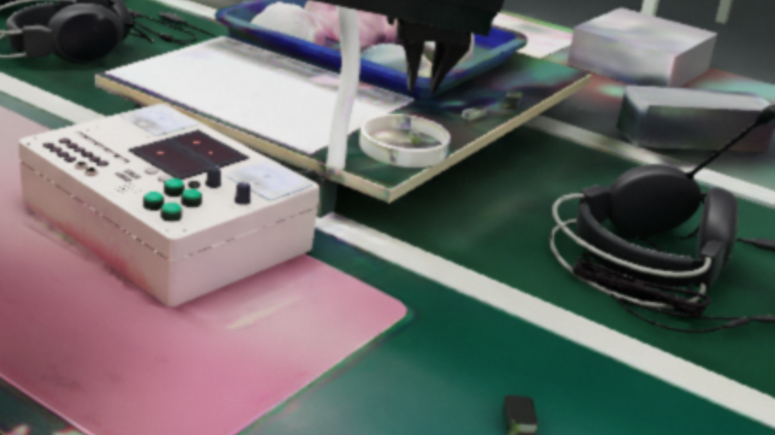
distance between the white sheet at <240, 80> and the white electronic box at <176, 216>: 0.37 meters
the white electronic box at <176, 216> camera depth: 0.91 meters
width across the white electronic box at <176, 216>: 0.28 meters
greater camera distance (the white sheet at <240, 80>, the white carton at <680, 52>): The white carton
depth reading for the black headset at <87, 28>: 1.40 meters
